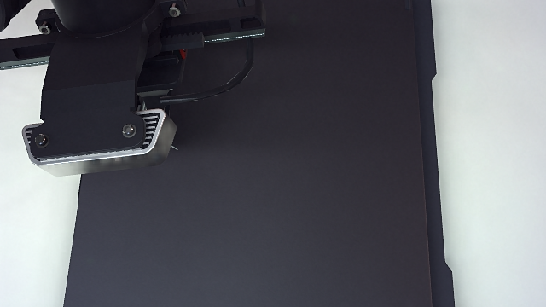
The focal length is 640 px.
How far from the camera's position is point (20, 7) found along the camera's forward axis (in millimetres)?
278

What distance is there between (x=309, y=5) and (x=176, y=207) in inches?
7.73

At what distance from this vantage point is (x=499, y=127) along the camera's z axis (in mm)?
527

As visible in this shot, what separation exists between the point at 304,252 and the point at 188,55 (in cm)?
17.1

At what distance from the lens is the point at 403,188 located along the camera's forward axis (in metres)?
0.463

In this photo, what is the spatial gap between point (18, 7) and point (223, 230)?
0.691ft

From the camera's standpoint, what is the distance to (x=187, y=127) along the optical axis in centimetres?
46.0

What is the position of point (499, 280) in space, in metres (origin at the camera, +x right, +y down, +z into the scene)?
(0.169, 0.095, 0.479)

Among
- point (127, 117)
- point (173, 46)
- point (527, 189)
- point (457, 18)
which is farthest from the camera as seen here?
point (457, 18)

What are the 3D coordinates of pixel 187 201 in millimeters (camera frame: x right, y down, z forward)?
(-59, 33, 440)

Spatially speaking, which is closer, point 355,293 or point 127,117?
point 127,117

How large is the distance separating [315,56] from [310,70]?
0.013 meters

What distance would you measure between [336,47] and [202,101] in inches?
4.51

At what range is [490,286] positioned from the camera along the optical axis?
47.6 centimetres

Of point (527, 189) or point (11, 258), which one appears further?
point (527, 189)

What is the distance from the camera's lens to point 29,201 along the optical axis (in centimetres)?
45.2

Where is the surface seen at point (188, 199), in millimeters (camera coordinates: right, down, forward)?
(-58, 32, 441)

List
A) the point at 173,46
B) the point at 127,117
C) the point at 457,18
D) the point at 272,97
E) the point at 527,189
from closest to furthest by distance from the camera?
the point at 127,117 → the point at 173,46 → the point at 272,97 → the point at 527,189 → the point at 457,18

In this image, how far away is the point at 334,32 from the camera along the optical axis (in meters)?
0.505

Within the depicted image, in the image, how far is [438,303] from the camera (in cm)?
44.3

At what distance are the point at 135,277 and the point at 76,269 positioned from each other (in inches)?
1.50

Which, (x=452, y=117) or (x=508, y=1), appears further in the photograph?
(x=508, y=1)

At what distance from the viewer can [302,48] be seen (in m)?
0.496
